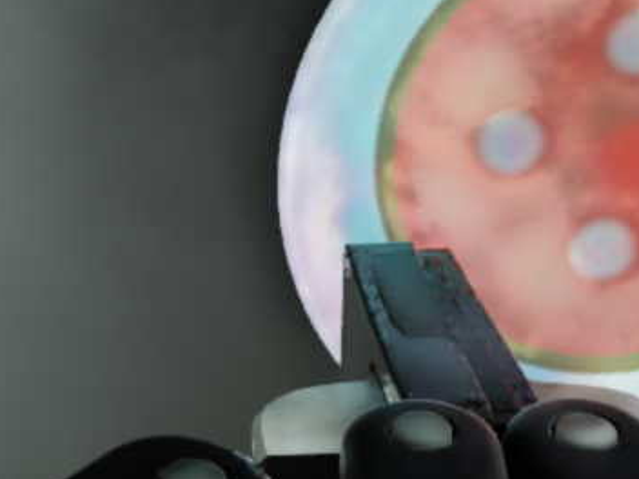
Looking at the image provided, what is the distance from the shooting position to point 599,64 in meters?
0.207

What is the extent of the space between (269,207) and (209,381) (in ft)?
0.086

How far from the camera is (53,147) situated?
20.6 cm

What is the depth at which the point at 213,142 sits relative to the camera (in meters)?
0.209

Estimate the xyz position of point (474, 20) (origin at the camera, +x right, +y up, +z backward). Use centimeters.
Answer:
(1.9, 2.6, -20.2)

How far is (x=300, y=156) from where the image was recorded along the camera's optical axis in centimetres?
19.8

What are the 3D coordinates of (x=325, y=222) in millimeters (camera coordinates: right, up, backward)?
(1, 2, -205)

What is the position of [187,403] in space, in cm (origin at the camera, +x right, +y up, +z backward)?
(-1.8, -2.2, -22.4)

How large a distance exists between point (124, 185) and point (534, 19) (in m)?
0.055

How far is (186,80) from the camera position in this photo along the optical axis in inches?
8.09

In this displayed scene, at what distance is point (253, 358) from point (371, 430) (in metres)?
0.095

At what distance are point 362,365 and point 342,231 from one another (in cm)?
4.9

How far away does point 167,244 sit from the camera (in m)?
0.214

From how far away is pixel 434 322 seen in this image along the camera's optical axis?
0.505ft

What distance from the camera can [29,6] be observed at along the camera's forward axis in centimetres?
19.9

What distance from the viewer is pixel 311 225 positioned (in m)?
0.203
